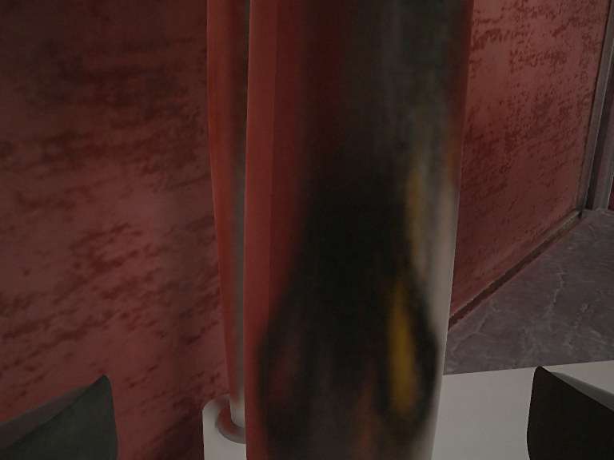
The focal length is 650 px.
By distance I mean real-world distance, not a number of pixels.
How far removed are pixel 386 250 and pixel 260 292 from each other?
1.6 centimetres

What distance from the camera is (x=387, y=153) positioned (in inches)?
2.53

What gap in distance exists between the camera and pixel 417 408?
3.08 inches

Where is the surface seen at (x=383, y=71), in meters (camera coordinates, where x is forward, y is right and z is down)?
(0.061, 0.007, -0.015)

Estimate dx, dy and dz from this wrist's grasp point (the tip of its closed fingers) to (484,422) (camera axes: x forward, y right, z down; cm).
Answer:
(18.7, 7.5, 5.7)

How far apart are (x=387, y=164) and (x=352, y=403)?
1.11 inches

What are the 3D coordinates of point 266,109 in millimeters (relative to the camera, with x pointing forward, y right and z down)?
(67, -4, -12)

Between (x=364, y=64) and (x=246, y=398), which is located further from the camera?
(x=246, y=398)

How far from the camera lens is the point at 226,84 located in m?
0.218

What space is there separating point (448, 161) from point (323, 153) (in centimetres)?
1.4

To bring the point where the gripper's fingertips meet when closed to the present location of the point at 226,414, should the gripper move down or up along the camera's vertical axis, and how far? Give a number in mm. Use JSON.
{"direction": "down", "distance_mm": 52}

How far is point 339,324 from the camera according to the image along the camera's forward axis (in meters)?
0.071

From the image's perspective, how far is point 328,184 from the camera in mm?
66

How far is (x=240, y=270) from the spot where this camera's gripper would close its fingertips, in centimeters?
14.8

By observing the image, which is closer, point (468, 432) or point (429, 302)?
point (429, 302)

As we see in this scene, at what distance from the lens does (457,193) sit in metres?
0.073

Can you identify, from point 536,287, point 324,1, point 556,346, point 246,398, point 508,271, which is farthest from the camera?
point 508,271

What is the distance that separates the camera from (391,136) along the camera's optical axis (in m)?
0.064

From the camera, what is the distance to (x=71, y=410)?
8.1cm

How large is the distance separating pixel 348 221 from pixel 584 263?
1.944 feet

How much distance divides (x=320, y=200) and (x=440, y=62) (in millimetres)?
18

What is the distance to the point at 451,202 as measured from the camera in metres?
0.072

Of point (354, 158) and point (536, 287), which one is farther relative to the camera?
point (536, 287)

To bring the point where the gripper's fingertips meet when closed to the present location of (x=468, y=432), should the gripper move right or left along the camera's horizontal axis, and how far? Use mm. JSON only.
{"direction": "right", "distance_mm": 66}

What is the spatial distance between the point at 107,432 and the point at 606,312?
49.9 cm

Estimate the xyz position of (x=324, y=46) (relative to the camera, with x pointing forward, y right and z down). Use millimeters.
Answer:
(61, 2, -17)

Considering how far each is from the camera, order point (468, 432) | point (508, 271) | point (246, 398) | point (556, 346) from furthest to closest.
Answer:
point (508, 271), point (556, 346), point (468, 432), point (246, 398)
